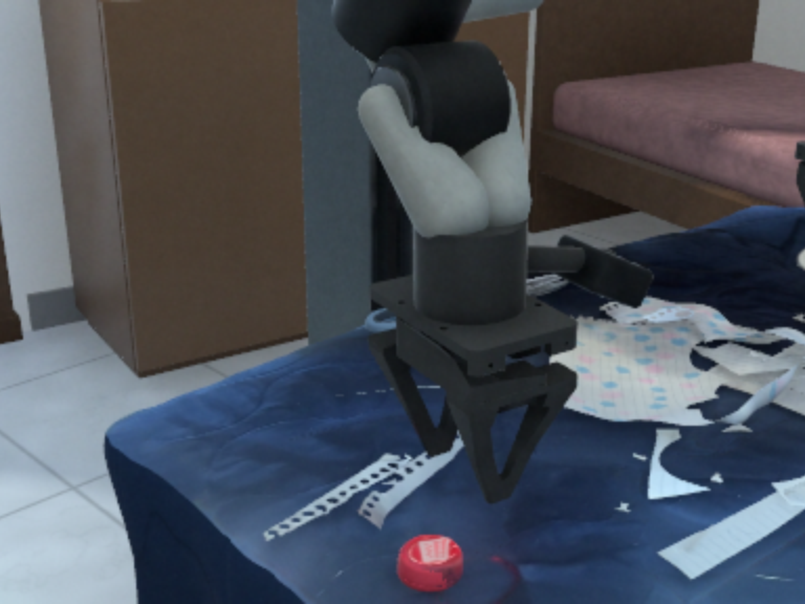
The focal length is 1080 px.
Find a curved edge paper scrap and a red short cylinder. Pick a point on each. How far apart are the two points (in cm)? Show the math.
Curved edge paper scrap: at (665, 479), depth ~ 70.7 cm
Red short cylinder: at (434, 561), depth ~ 59.4 cm
Offset across the image ~ 14.6 cm
Depth offset = 70.7 - 59.4 = 11.3 cm
Straight-line distance = sqrt(offset across the image**2 + depth offset**2) = sqrt(14.6**2 + 11.3**2) = 18.5 cm
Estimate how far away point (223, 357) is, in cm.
243.1
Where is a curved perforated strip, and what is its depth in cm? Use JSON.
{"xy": [399, 489], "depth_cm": 67.6}
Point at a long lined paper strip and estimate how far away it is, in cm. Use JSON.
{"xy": [699, 550], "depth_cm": 63.5}
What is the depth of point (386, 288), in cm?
56.8
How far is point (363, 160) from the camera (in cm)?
112.5
